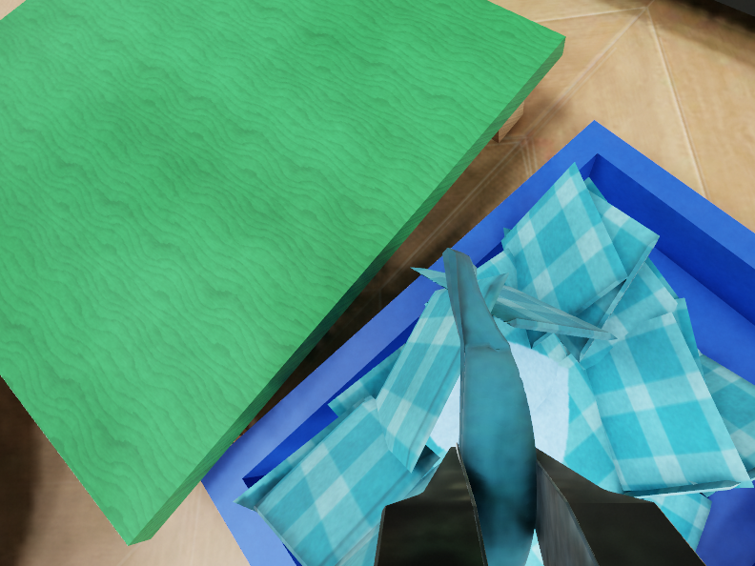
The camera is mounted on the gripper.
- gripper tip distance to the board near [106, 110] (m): 0.449
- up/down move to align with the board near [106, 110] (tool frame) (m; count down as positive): -0.147
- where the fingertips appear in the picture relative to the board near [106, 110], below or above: below
